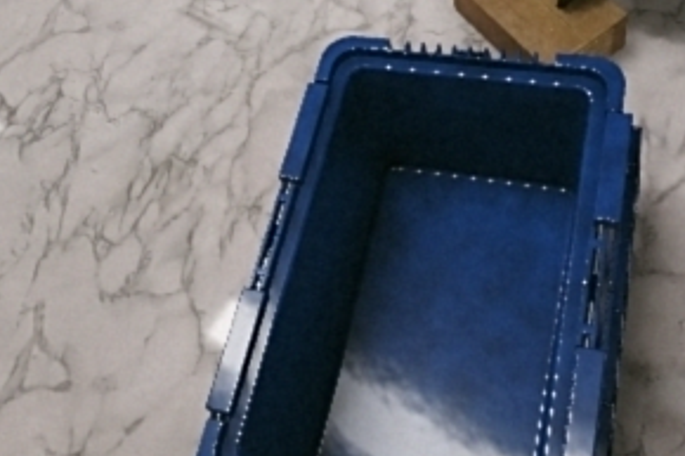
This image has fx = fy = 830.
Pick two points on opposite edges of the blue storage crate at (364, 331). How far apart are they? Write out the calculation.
Real size ~ 21.3 cm
Opposite edges: (255, 265), (625, 332)
Size in the image = sqrt((625 - 255)**2 + (332 - 265)**2) = 376 px
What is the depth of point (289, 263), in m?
0.499
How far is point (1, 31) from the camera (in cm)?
83.5
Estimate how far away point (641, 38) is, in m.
0.686
